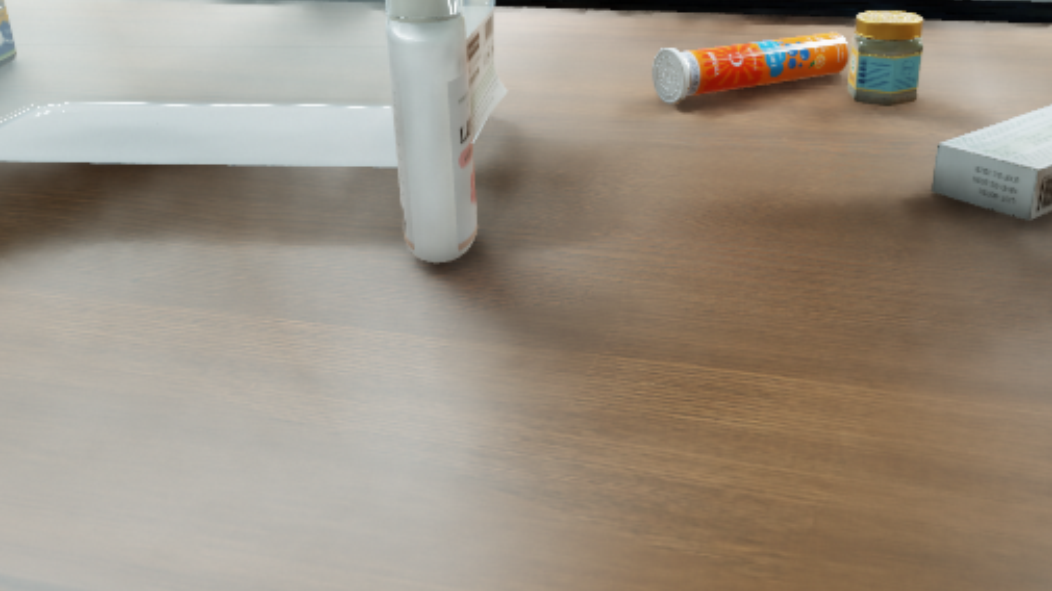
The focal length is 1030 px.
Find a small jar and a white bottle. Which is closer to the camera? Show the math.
Small jar: pixel (875, 73), depth ≈ 62.2 cm
White bottle: pixel (442, 190), depth ≈ 41.3 cm
Compare the depths: 41.3 < 62.2
Closer: white bottle
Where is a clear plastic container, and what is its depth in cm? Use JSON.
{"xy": [67, 19], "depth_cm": 51.3}
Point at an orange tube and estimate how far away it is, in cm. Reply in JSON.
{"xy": [742, 65], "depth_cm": 64.4}
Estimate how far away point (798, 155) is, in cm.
54.8
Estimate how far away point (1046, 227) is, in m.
0.45
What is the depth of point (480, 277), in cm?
41.7
